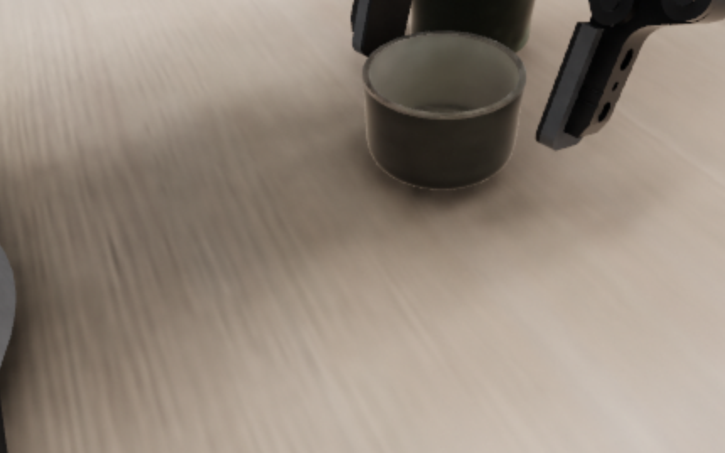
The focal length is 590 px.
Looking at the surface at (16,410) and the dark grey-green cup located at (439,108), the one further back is the dark grey-green cup located at (439,108).
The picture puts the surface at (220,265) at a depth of 19.4 cm.
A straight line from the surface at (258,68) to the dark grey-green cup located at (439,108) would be 9.2 cm long.
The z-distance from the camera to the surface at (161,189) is 22.4 cm.
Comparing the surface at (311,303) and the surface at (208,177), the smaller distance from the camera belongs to the surface at (311,303).
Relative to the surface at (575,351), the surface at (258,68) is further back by 12.0 cm.
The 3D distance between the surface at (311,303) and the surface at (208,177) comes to 7.5 cm.
